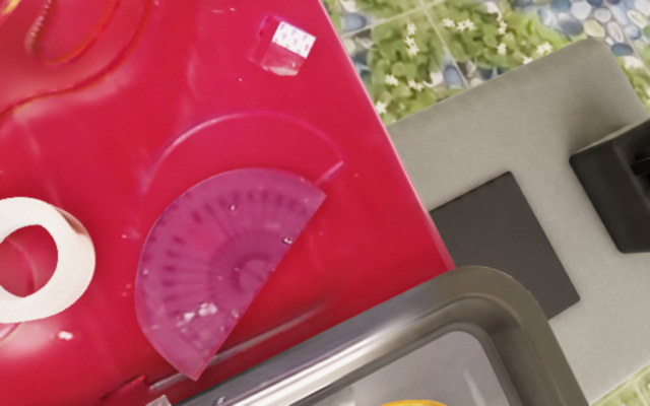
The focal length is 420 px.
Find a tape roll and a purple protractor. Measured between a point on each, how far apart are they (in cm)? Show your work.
Tape roll: pixel (53, 219), depth ≈ 16.9 cm
Purple protractor: pixel (236, 223), depth ≈ 19.3 cm
Gap in the image plane ≈ 6.9 cm
Depth gap = 19.3 - 16.9 = 2.4 cm
Distance = √(gap in the image plane² + depth gap²) = √(6.9² + 2.4²) = 7.3 cm
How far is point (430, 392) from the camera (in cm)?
19.3
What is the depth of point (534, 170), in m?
0.592
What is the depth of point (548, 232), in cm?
57.9
